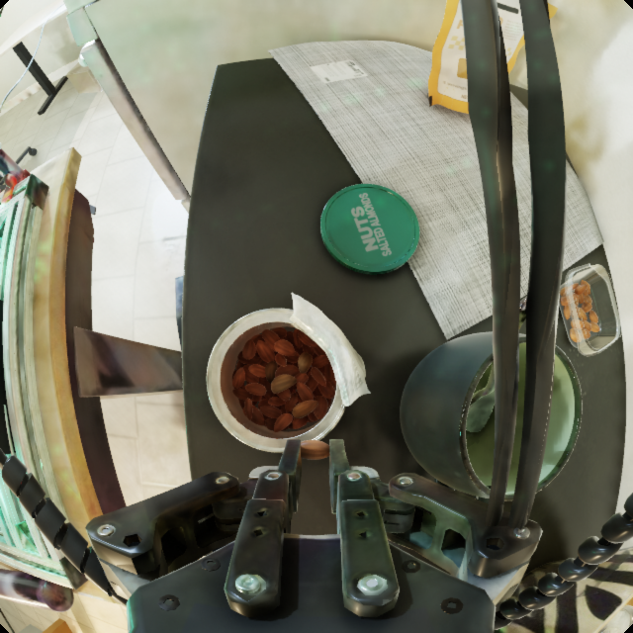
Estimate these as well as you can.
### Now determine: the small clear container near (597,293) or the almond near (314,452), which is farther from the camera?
The small clear container

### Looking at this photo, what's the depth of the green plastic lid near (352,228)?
250 mm

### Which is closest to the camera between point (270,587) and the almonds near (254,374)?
Point (270,587)

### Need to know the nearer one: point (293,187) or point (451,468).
Point (451,468)

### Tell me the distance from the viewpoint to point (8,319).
207 mm

